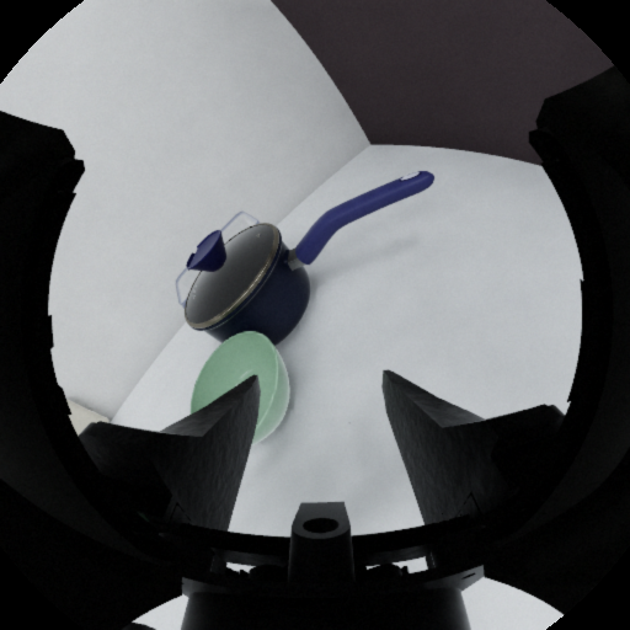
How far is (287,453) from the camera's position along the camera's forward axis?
9.34 inches

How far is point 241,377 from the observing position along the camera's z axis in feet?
1.002

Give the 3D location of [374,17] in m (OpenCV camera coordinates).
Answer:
(0.087, -0.433, 0.210)

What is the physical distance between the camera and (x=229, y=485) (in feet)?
0.268

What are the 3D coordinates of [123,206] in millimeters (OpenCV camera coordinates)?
(-331, -188, 356)

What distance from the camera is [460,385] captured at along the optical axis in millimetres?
187

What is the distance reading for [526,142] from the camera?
23.0 centimetres

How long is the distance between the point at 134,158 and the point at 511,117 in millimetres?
572

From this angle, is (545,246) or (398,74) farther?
(398,74)

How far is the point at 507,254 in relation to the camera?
217mm

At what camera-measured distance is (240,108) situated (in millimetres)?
370

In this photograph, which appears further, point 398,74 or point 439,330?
point 398,74

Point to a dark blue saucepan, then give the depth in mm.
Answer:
(277,300), 286 mm

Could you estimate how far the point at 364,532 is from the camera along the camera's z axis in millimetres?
159

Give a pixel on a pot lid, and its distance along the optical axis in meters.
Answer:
(223, 272), 0.291 meters

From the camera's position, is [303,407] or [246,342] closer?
[303,407]

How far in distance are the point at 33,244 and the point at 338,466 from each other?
239 millimetres

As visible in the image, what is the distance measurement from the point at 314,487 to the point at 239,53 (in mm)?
644

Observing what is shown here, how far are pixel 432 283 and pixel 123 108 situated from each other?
53.4cm
